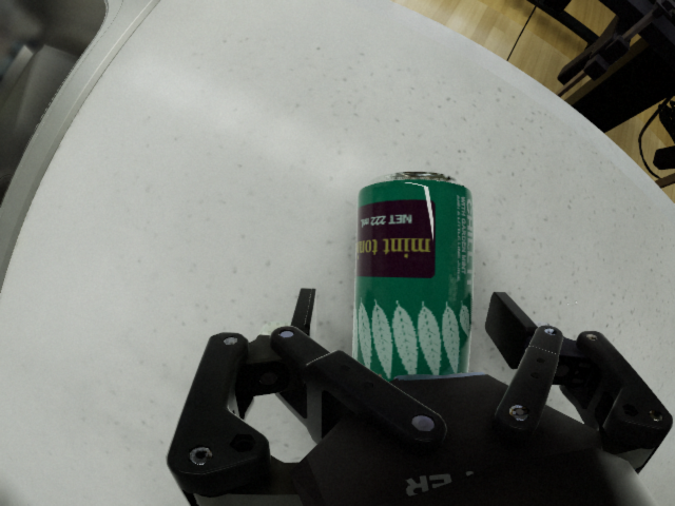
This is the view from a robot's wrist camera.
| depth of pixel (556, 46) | 1.118 m |
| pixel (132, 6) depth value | 0.204 m |
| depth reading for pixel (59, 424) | 0.185 m |
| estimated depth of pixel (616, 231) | 0.195 m |
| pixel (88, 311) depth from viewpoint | 0.192 m |
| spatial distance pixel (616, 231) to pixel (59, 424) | 0.448 m |
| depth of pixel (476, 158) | 0.198 m |
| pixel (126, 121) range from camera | 0.201 m |
